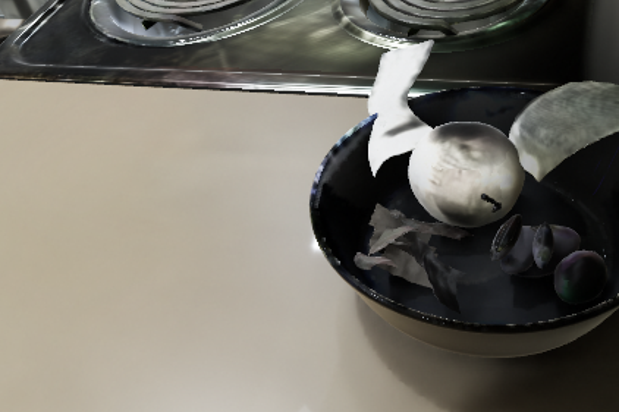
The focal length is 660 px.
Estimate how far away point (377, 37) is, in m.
0.543
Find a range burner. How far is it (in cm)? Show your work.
Pixel: (448, 0)
Opposite edges: (370, 3), (519, 3)
Size in the image = 519 - 370 = 149 px
Actual size ≈ 12.1 cm
Distance from the camera = focal length · actual size / size in the image = 660 · 12.1 / 149 = 53.6 cm
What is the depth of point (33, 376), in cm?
36.6
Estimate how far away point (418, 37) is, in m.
0.532
